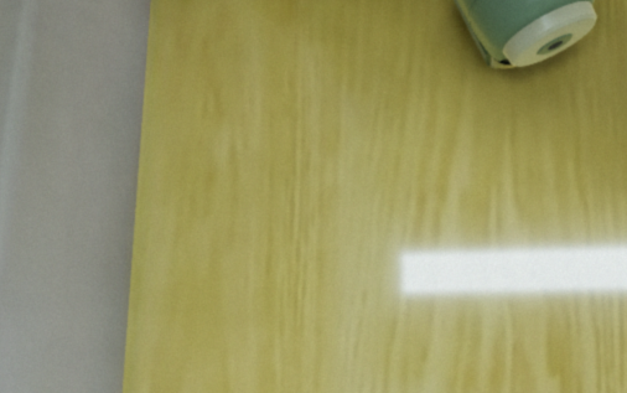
What distance is the green pencil sharpener near x=522, y=11 from the camera at (centimeters)? Return JSON.
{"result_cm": 34}
So how far away from us is pixel x=402, y=176 in this picture (centimeters)? Return JSON.
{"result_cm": 41}
quick check: pixel x=36, y=96 or pixel x=161, y=83 closer to cam? Return JSON.
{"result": "pixel x=36, y=96"}
Compute the depth of pixel x=523, y=119 in camera coordinates. Report lengths in centimeters. Return JSON.
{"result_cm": 40}
What depth would a depth sensor at the camera report for pixel x=345, y=268 (centimeters)? Return JSON.
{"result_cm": 42}
Estimate depth: pixel x=490, y=96. Report lengths in centimeters. Return JSON.
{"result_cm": 41}
